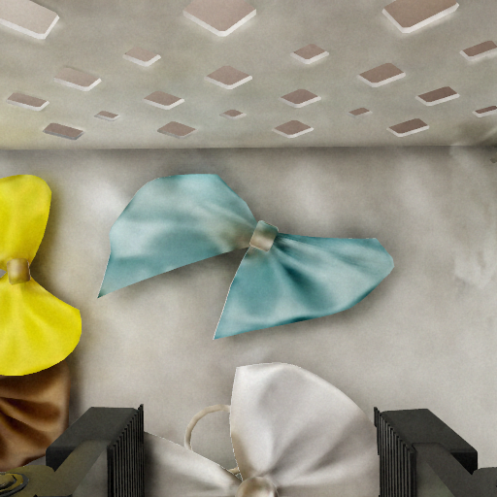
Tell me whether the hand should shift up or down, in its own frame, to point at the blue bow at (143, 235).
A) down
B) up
B
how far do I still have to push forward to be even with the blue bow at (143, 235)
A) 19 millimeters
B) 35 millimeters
A
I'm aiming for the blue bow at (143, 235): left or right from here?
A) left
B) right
A
